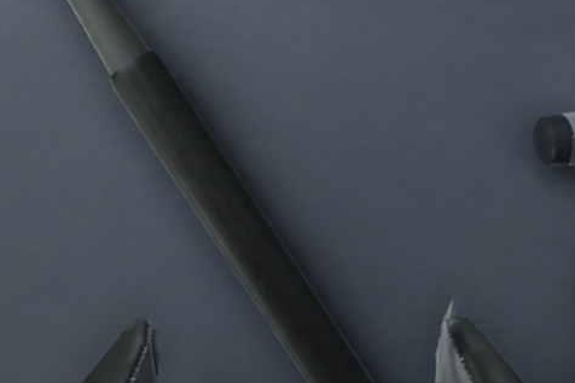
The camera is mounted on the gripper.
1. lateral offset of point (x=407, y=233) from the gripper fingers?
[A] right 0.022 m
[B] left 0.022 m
[A] right 0.022 m
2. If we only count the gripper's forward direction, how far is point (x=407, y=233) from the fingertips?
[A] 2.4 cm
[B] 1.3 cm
[A] 2.4 cm
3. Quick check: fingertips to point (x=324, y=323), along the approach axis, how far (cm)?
0.8 cm.
